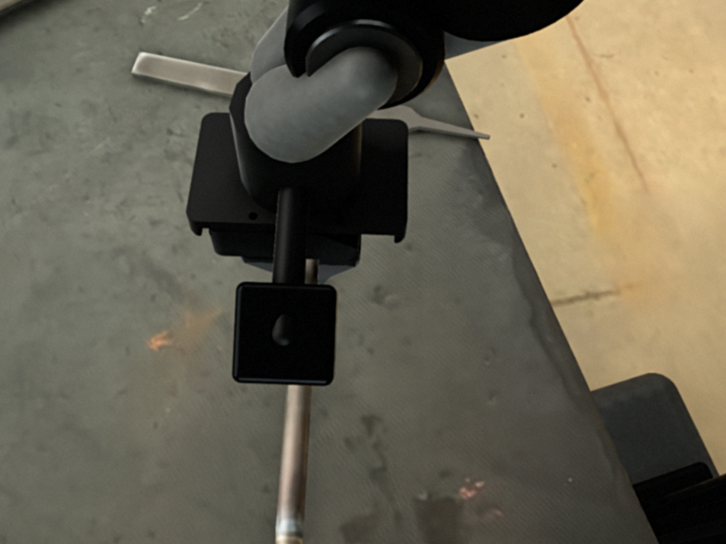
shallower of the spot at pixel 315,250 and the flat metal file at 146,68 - The spot at pixel 315,250
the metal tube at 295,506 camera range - 15.6in
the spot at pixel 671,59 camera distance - 70.7in
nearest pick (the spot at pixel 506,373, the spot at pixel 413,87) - The spot at pixel 413,87
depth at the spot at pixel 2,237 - 20.3in
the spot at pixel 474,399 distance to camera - 19.5in
